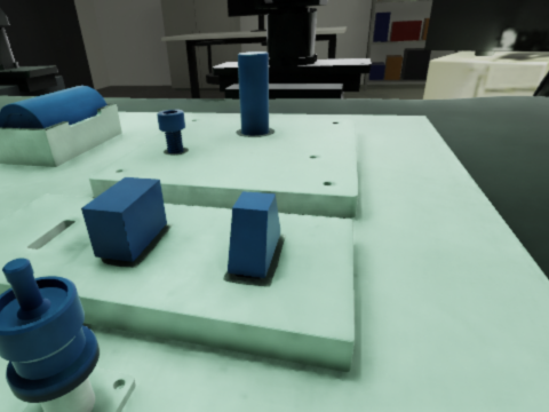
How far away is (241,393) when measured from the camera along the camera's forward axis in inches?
2.76

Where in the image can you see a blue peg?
[255, 87]

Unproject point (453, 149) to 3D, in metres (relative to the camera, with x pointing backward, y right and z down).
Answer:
(-0.216, 0.102, -0.033)

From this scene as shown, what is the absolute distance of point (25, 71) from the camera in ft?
1.70

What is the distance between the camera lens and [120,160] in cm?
16.4

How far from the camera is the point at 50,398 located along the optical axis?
53mm

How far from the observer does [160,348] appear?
7.9 cm

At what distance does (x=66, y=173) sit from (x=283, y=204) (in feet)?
0.39

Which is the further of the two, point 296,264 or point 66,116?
point 66,116

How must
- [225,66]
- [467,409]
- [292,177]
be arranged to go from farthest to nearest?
1. [225,66]
2. [292,177]
3. [467,409]

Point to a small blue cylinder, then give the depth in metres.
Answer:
[177,123], 0.164 metres

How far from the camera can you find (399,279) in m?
0.10

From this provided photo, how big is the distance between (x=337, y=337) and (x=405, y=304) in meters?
0.03

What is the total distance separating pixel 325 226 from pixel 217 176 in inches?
2.17

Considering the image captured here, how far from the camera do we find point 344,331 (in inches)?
2.89

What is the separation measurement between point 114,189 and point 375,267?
78 millimetres

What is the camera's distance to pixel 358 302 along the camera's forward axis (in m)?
0.09

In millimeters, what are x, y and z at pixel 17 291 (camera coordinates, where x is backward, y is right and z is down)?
(-50, -38, 13)

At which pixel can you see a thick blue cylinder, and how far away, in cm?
[28,115], 17.6 cm

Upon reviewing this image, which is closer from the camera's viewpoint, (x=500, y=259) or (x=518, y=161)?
(x=500, y=259)

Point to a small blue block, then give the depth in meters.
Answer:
(125,214), 0.086 meters
